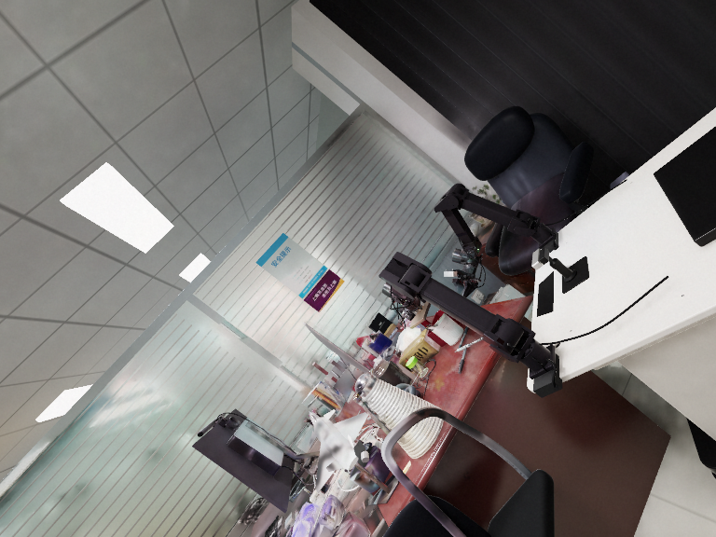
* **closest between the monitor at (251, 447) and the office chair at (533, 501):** The office chair
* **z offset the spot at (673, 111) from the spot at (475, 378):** 60 centimeters
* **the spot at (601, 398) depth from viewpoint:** 109 centimeters
